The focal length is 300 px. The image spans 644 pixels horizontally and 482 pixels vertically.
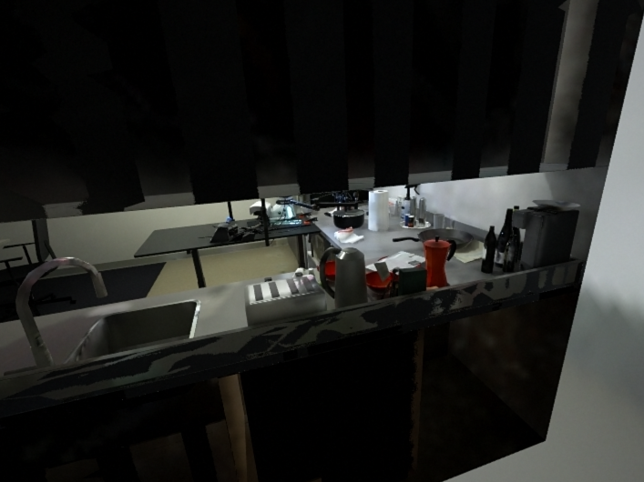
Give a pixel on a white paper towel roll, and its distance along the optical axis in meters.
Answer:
(376, 201), 2.122 meters

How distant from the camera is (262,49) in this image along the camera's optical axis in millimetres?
948

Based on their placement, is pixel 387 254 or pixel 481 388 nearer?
pixel 387 254

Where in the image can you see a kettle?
(352, 257)

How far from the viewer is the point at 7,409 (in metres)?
0.793

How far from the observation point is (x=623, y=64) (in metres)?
1.048

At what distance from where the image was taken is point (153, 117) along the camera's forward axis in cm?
92.2

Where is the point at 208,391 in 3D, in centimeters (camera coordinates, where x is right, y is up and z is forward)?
(-40.9, -54.4, 109.6)

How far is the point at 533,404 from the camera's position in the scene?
160.5cm

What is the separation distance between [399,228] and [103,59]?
1.911 meters

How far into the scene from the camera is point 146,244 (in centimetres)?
206.5

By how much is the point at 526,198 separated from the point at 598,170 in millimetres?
333

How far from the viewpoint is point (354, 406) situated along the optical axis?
1.122m

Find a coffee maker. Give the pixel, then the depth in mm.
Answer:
[554,225], 1176 mm

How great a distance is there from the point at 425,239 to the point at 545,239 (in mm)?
764

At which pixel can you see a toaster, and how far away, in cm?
(301, 295), 97.8 cm

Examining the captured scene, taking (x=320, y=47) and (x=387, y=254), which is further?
(x=387, y=254)

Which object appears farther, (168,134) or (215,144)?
(168,134)

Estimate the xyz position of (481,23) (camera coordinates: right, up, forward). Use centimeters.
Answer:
(45.0, 61.3, 84.1)

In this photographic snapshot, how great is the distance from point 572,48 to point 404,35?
914 mm

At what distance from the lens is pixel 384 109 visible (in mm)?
836
